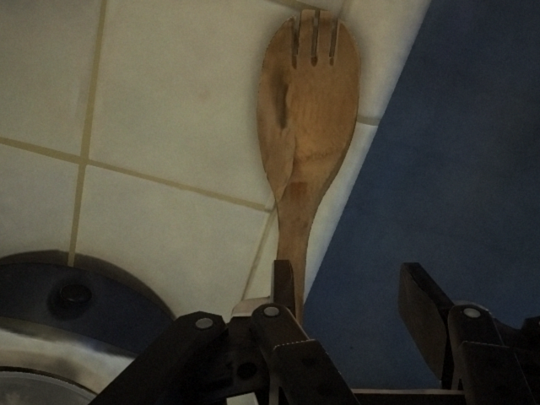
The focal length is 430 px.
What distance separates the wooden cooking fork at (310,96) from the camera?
About 22.6 cm
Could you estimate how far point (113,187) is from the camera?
About 25.1 cm
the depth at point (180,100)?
About 23.0 cm
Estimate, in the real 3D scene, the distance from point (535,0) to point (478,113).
About 29.6 cm
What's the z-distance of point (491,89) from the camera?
About 113.2 cm
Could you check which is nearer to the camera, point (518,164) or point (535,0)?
Point (535,0)
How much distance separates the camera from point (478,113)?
About 116.0 cm
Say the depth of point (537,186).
About 125.8 cm
